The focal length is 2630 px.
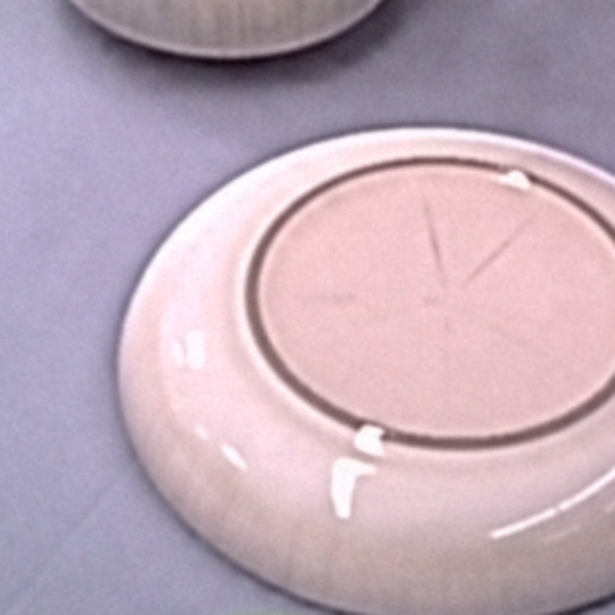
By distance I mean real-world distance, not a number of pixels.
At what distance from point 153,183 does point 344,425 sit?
13.9cm

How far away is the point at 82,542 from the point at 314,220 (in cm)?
11.3

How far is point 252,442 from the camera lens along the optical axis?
0.688 metres

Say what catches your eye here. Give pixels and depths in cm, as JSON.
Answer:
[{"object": "white plate", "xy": [482, 419], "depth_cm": 69.0}]

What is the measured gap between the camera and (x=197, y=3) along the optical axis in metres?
0.793

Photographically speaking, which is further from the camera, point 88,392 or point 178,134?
point 178,134

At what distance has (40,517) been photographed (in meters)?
0.702

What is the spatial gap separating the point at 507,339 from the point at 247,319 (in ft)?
0.230

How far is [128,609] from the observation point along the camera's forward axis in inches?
26.85

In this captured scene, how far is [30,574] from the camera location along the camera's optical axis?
0.689m

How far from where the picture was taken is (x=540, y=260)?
2.398 feet

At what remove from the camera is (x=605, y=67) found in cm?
83.4

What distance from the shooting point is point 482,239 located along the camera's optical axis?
73.6 cm

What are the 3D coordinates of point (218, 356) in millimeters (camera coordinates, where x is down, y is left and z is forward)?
(13, 24, 705)

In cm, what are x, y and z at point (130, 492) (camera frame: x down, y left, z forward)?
(4.9, 4.7, 70.9)

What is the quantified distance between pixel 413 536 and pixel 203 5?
0.201 m
